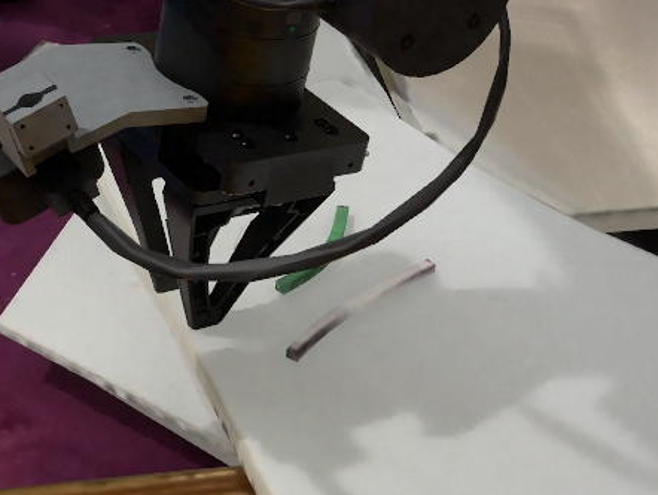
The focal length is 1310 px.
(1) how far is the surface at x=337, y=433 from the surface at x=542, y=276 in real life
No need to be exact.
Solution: 15 cm
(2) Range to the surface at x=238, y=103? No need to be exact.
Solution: 47 cm
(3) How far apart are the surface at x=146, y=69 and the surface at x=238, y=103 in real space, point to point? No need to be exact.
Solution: 4 cm
